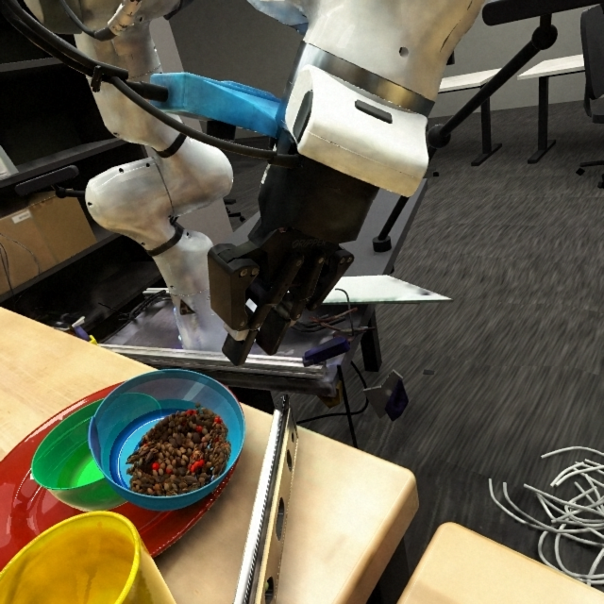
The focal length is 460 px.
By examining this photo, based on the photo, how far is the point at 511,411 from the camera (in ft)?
5.440

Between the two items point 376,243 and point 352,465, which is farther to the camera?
point 376,243

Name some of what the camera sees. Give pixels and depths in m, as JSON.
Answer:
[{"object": "spirit level", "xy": [266, 510], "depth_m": 0.336}]

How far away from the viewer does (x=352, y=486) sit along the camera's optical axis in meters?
0.387

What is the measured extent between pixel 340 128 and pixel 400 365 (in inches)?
74.62

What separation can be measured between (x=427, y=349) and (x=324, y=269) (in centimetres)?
179.3

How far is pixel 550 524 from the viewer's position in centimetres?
127.8

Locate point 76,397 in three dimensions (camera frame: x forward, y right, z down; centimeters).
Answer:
(58.9, -28.8, 12.3)

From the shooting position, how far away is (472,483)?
1442mm

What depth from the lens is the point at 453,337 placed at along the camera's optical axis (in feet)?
6.950

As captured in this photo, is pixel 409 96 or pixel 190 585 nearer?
pixel 409 96

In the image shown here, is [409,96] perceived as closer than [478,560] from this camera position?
Yes

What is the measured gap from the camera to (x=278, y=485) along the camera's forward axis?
1.172 ft

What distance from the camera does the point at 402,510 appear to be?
36.8cm

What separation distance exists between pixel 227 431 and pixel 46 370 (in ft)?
1.314

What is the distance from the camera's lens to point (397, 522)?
36.4cm

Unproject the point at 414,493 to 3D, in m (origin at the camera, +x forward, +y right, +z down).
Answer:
(0.384, 0.094, 0.159)

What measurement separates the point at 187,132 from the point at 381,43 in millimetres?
112
